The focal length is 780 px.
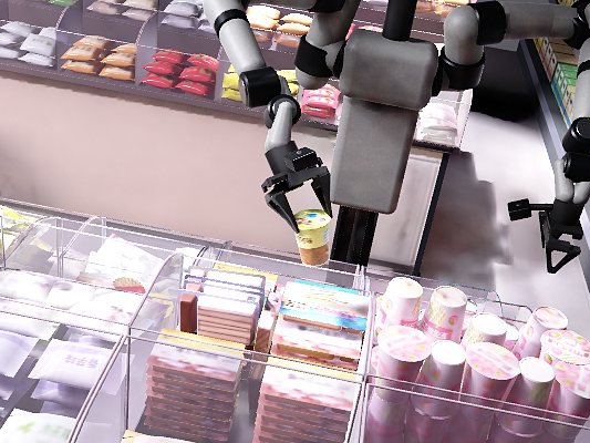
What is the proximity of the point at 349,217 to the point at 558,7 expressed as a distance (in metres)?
0.713

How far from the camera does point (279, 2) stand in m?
1.570

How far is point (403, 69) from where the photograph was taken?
1.621m

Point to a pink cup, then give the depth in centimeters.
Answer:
(566,349), 98.2 centimeters

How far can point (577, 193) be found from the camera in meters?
1.487

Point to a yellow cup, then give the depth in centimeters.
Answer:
(310, 230), 131.1 centimeters

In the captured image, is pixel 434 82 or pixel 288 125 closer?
pixel 288 125

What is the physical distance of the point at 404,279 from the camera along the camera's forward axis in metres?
1.070

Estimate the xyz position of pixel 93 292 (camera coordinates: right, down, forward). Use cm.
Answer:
(-31.5, 11.2, 122.3)

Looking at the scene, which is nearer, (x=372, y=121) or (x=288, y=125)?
(x=288, y=125)

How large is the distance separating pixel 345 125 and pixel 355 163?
3.70 inches

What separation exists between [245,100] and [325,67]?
40.5 centimetres

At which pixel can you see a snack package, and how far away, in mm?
(335, 310), 1085 mm

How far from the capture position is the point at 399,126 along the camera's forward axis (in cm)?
171.8

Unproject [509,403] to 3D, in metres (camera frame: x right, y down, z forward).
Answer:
(0.255, 0.216, 0.926)

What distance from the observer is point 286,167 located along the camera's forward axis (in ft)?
4.290

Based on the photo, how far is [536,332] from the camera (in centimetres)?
103.2

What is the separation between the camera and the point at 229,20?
140.3cm

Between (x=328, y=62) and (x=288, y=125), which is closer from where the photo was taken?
(x=288, y=125)

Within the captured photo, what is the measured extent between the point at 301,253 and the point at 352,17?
1.916ft
